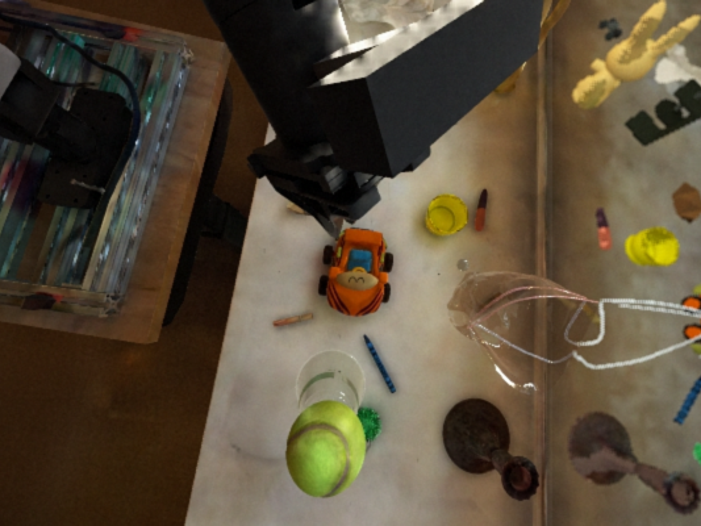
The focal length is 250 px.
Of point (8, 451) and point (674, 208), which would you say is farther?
point (8, 451)

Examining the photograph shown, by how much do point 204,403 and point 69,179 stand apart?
3.463ft

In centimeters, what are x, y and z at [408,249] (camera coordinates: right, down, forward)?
(9.0, -2.2, 38.4)

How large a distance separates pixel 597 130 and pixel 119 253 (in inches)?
28.16

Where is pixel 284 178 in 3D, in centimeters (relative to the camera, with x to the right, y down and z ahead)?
(-4.2, -5.5, 16.7)

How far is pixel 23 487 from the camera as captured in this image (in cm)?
107.5

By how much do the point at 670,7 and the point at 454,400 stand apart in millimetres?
512

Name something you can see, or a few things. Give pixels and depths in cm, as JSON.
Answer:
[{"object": "clear plastic bag", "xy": [499, 324], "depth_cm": 36.9}, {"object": "yellow bowl", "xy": [439, 217], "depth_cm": 38.8}, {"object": "orange toy car", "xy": [362, 291], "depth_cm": 31.5}, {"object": "dark candlestick holder", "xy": [466, 424], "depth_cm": 33.4}, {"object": "thick cable", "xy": [40, 25], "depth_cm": 45.5}, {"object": "tennis ball", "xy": [325, 468], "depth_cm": 18.0}]

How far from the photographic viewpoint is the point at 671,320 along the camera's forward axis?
0.22m

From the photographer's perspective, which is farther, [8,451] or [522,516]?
[8,451]

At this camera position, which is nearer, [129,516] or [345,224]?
[345,224]

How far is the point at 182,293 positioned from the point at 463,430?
0.54 metres

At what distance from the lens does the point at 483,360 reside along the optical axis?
361 mm

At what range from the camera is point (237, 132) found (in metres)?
1.34

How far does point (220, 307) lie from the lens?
120.4 cm

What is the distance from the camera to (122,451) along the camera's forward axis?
3.617 ft

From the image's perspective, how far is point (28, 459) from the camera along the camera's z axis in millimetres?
1090

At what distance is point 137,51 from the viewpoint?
48.1cm
